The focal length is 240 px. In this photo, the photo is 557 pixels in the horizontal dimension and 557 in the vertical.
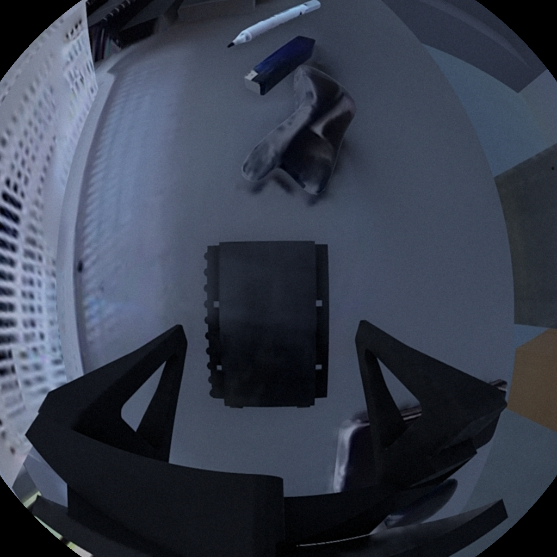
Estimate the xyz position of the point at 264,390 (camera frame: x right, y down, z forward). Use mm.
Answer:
(-7, 60, 116)

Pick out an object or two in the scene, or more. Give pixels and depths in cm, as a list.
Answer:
- white marker (261, 28): 13.1 cm
- black rectangular block (278, 284): 11.9 cm
- blue lighter (302, 45): 12.9 cm

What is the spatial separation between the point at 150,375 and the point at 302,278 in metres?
0.084

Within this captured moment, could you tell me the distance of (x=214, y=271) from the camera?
5.02 inches

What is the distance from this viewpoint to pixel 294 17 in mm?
140

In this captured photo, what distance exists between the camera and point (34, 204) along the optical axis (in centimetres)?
9.2

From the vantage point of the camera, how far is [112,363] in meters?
0.065

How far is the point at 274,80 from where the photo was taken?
131mm

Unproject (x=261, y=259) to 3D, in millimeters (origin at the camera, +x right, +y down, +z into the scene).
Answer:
(-9, -10, 119)

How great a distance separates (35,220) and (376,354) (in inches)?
8.73

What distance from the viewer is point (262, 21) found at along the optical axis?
12.8 cm

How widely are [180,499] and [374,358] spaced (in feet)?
0.319

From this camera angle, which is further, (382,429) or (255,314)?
(255,314)

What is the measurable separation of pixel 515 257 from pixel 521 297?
0.154 feet

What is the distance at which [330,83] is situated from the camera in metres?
0.122

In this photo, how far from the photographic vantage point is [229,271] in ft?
0.390

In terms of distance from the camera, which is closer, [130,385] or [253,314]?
[130,385]
